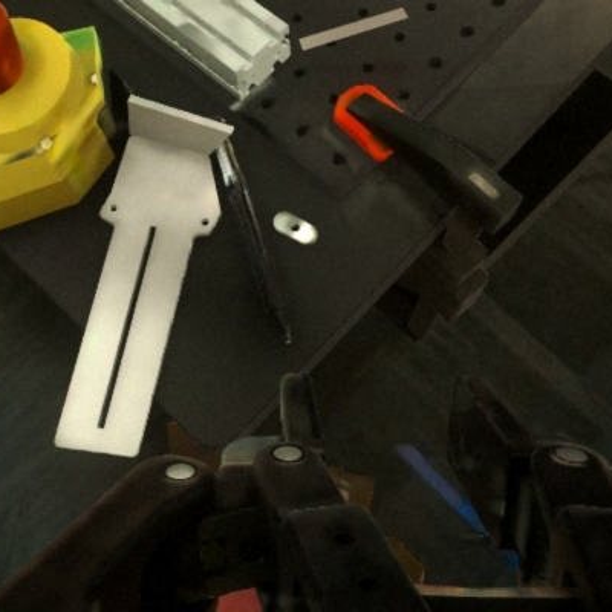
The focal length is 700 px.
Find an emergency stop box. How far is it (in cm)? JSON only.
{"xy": [26, 83], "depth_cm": 32.2}
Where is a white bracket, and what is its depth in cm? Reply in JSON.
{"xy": [164, 169], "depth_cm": 37.2}
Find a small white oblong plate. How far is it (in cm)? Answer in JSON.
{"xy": [305, 234], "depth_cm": 35.1}
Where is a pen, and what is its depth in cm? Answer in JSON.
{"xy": [251, 239], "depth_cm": 34.6}
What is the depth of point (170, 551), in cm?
11.2
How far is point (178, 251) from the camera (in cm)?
35.5
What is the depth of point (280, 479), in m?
0.111
